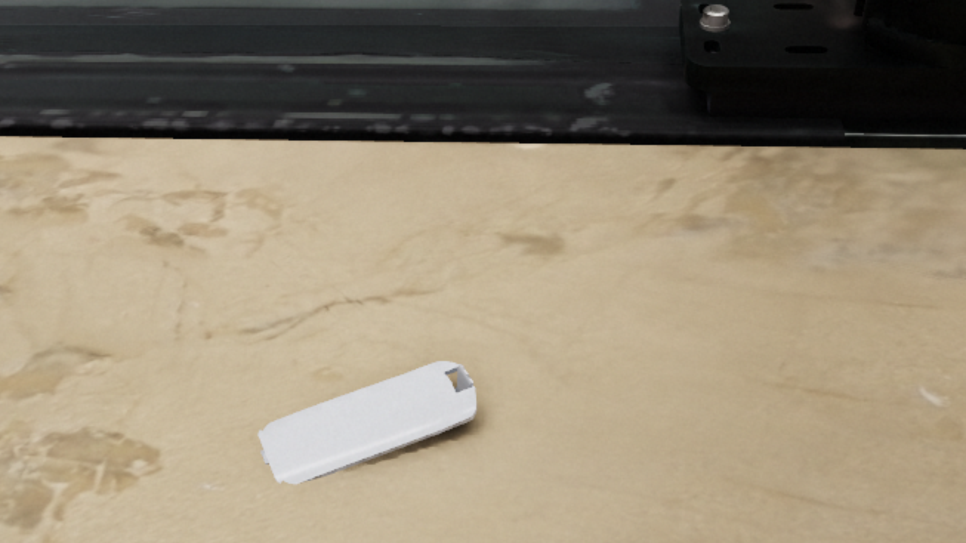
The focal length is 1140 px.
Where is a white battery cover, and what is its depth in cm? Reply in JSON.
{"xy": [351, 440], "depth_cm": 31.6}
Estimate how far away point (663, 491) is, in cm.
30.0
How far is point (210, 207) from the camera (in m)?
0.419
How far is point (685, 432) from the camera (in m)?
0.316
